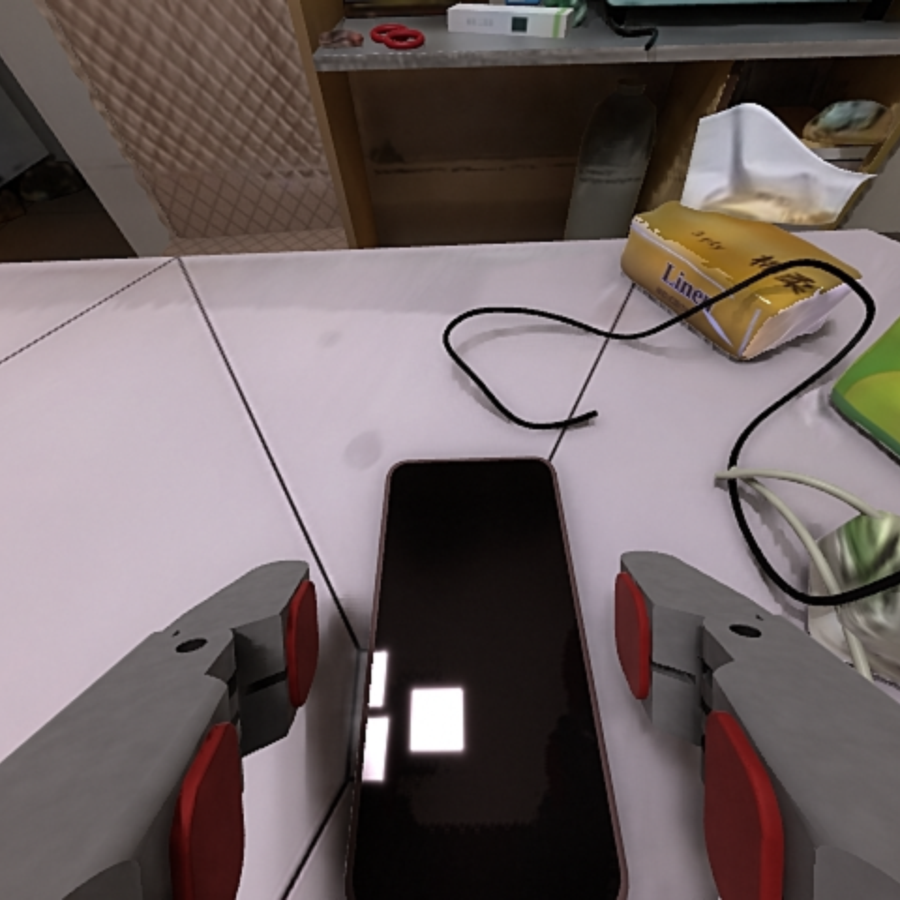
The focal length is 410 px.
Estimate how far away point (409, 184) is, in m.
0.855
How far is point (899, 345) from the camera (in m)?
0.205
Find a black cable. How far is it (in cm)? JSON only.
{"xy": [859, 336], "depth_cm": 24.2}
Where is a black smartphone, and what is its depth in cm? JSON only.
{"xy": [484, 735], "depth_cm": 14.6}
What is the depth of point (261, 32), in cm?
69.9
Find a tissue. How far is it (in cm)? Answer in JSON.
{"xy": [726, 156], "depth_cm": 28.1}
